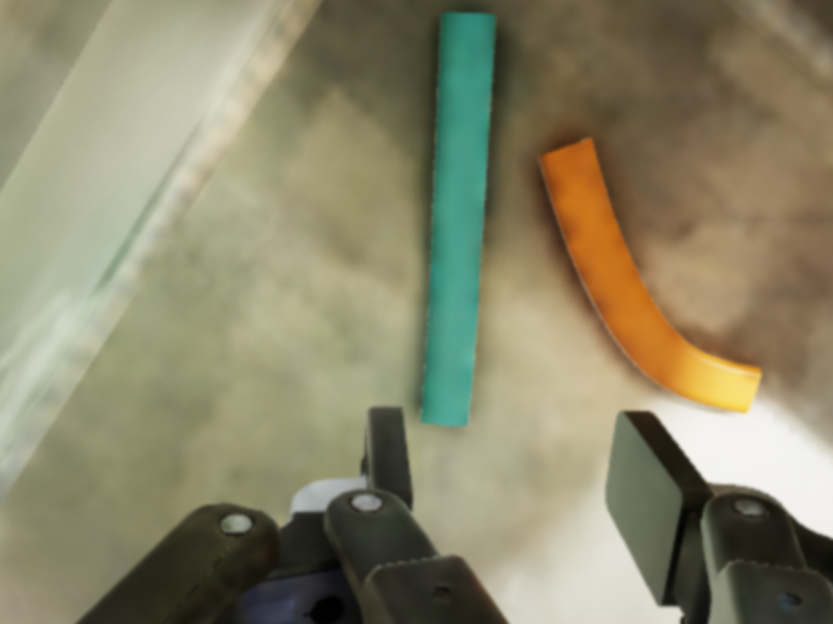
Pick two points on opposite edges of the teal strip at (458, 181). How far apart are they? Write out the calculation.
Actual size: about 12.2 cm
Edges: (445, 425), (468, 12)
Size in pixels = sqrt((468 - 445)^2 + (425 - 12)^2) = 414 px
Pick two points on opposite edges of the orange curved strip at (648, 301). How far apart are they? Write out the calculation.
Actual size: about 10.2 cm
Edges: (541, 155), (729, 410)
Size in pixels = sqrt((729 - 541)^2 + (410 - 155)^2) = 317 px
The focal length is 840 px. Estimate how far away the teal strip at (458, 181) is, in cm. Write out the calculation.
Depth = focal length * actual size / size in pixels = 840 * 12.2 / 414 = 24.8 cm
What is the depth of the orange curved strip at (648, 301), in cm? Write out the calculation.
Depth = focal length * actual size / size in pixels = 840 * 10.2 / 317 = 27.0 cm
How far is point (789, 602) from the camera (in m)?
0.10
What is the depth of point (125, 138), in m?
0.19
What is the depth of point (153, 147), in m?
0.22
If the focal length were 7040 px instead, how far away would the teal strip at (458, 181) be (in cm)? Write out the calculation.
Depth = focal length * actual size / size in pixels = 7040 * 12.2 / 414 = 207.5 cm
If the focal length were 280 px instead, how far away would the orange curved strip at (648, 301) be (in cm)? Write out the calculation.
Depth = focal length * actual size / size in pixels = 280 * 10.2 / 317 = 9.0 cm
